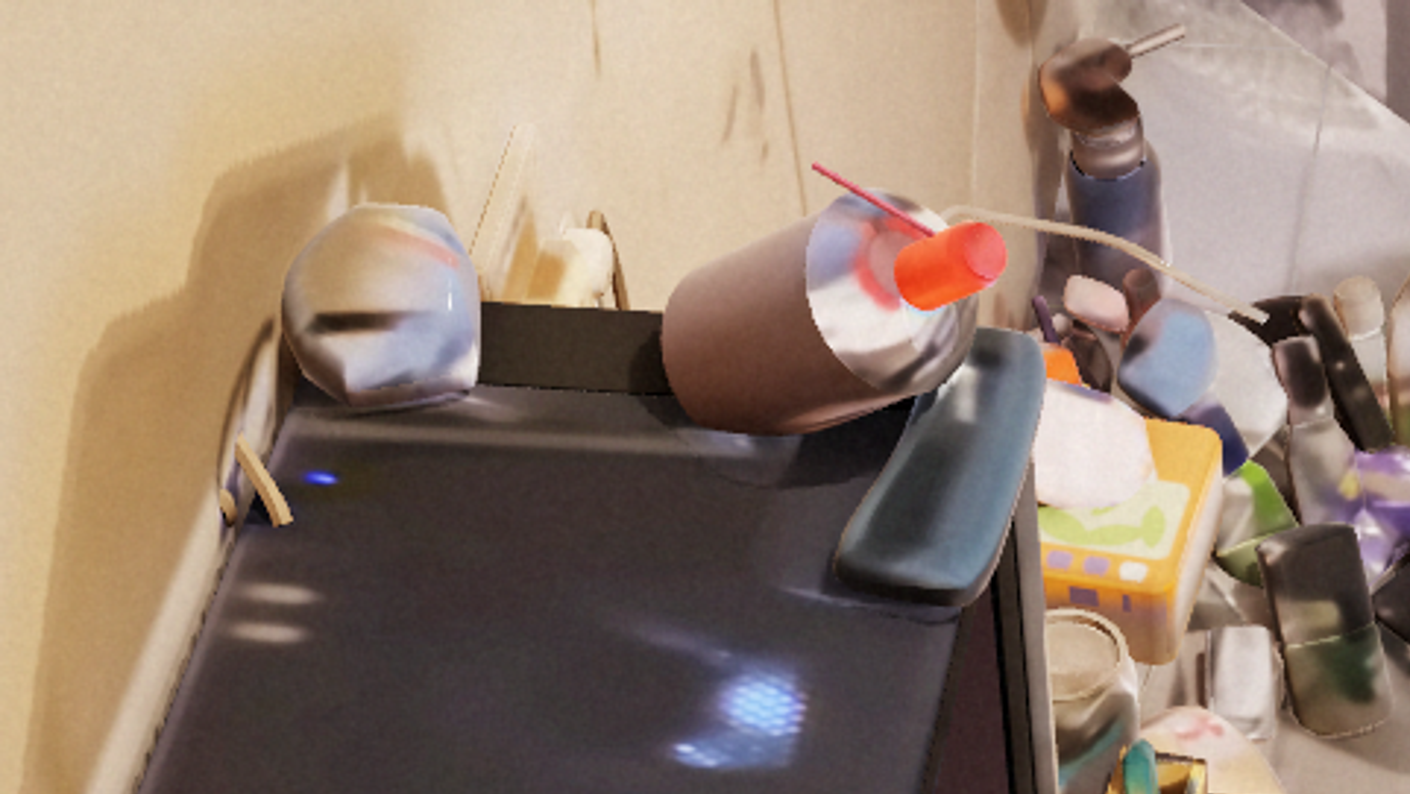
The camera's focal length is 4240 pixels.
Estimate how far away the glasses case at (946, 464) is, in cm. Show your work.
Actual span ≈ 4.1 cm
Edge pixels: (897, 447), (1020, 489)
Apparent span = √((1020 − 897)² + (489 − 447)²) = 130 px
Distance from the camera = focal length × actual span / apparent span = 4240 × 4.1 / 130 = 133.7 cm
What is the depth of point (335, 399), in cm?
134.7
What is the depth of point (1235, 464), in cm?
218.1
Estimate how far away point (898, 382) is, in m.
1.275
